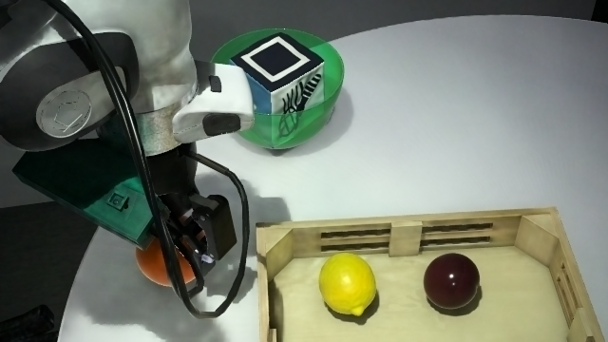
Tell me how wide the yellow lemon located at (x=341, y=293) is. Looks like 2.2 inches.
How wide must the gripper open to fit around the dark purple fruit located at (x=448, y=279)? roughly 2.1 inches
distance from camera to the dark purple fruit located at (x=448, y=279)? It's about 32.0 inches away.
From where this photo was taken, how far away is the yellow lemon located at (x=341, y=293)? About 31.8 inches from the camera.
